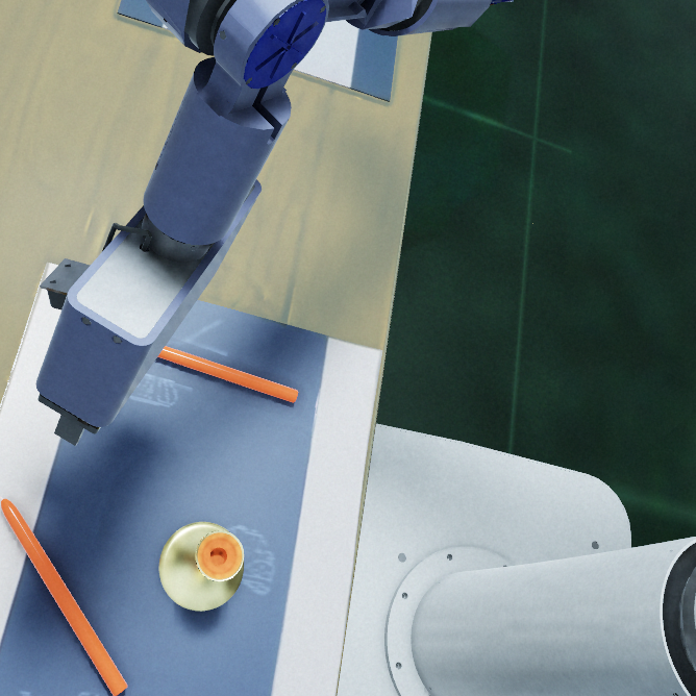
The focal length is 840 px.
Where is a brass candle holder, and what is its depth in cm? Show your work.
Position in the image: (199, 553)
Endpoints: (201, 522), (201, 610)
Apparent span = 610 - 522 = 88 px
Physical span ≈ 6.5 cm
Distance from the camera = focal length × physical span / apparent span = 840 × 6.5 / 88 = 62.0 cm
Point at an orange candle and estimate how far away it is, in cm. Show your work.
Position in the image: (43, 560)
Endpoints: (0, 496), (121, 691)
Apparent span = √((121 - 0)² + (691 - 496)²) = 229 px
Physical span ≈ 16.6 cm
Distance from the camera = focal length × physical span / apparent span = 840 × 16.6 / 229 = 60.9 cm
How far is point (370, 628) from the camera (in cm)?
111.0
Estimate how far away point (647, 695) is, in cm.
71.9
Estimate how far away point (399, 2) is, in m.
0.468
